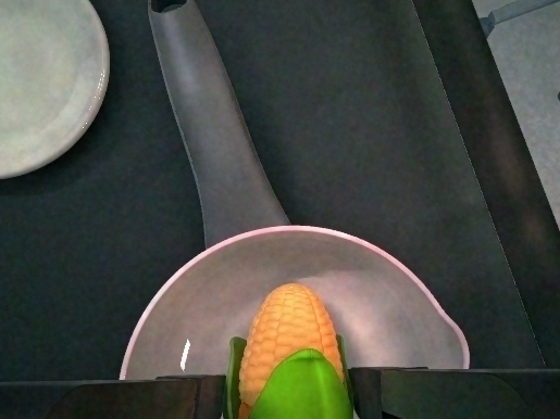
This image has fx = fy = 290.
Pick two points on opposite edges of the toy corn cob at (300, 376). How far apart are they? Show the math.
Physical size ~ 4.3 cm
Endpoints: (226, 376), (349, 376)
Size in the image = 349 - 226 = 123 px
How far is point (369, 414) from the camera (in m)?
0.09
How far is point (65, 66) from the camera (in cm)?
13.0
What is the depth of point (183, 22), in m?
0.09
